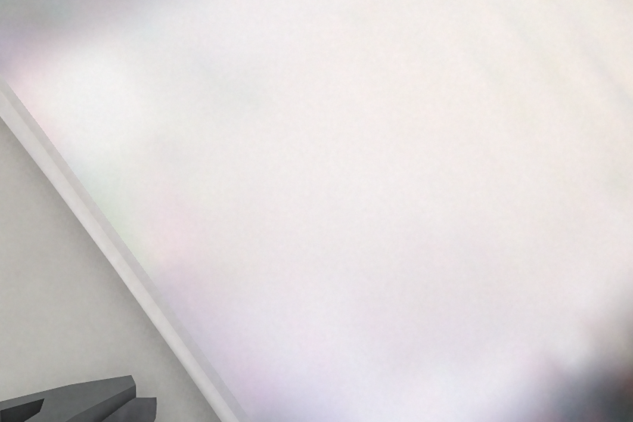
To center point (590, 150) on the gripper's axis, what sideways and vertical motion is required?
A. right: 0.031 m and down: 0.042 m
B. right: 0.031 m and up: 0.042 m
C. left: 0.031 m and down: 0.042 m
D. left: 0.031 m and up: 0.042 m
B. right: 0.031 m and up: 0.042 m
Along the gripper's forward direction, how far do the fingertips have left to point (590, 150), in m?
0.006 m
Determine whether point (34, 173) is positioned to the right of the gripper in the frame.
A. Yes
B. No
B. No
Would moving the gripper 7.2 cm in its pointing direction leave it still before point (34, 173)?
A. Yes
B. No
B. No
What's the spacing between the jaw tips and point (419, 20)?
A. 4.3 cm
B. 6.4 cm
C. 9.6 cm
B. 6.4 cm
